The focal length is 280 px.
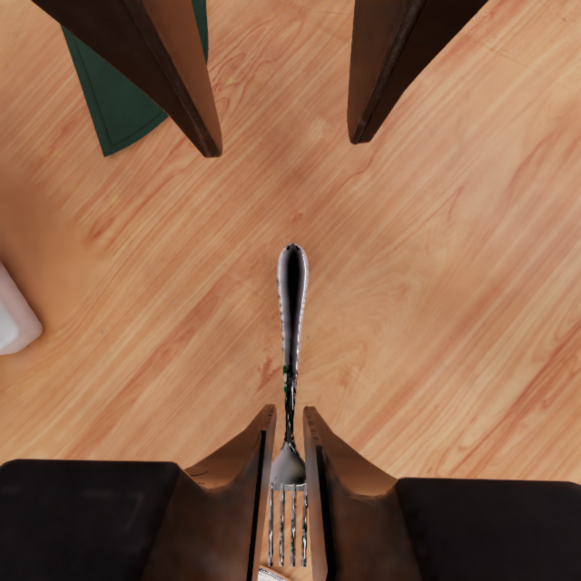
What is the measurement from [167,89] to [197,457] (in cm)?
21.0

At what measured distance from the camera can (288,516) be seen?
18.6 cm

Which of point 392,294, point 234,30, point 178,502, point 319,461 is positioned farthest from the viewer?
point 234,30

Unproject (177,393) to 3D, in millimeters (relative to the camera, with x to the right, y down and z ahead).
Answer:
(-80, 73, 196)

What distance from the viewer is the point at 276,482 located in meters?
0.134

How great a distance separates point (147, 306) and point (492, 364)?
24.4 centimetres

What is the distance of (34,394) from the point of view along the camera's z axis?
0.661 feet

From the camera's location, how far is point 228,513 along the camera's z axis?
0.054 meters

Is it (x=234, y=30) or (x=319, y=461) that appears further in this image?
(x=234, y=30)

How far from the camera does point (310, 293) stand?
0.645ft

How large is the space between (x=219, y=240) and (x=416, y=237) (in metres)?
0.141

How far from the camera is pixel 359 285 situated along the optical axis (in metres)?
0.195

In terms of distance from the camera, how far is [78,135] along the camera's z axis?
0.214m

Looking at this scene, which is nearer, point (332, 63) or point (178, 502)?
point (178, 502)

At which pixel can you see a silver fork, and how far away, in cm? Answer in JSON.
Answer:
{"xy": [294, 477], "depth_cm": 13.3}

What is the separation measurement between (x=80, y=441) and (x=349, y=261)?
0.231 metres

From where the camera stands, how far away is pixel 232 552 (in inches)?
2.37

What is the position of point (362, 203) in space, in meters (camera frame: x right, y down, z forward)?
(0.052, -0.062, 0.199)
